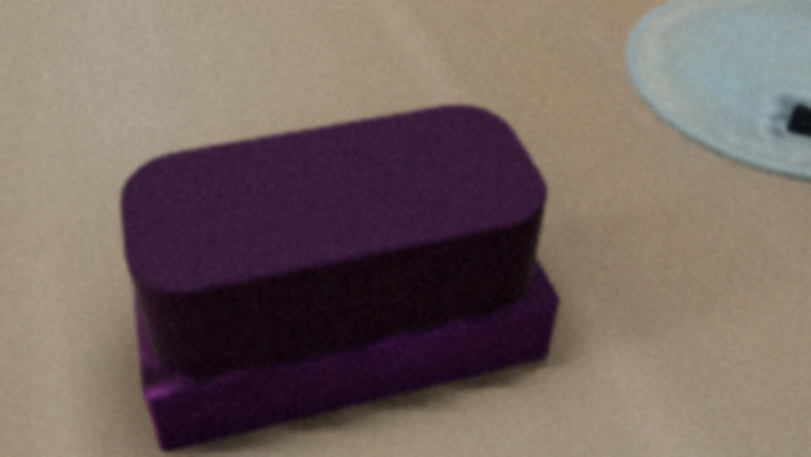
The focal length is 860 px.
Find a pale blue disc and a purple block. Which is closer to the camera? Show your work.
Pale blue disc: pixel (756, 70), depth ≈ 20.4 cm
Purple block: pixel (437, 215), depth ≈ 12.2 cm
Compare the depths: 12.2 < 20.4
Closer to the camera: purple block
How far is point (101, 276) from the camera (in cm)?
15.6
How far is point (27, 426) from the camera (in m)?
0.133
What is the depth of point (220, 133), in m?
0.187
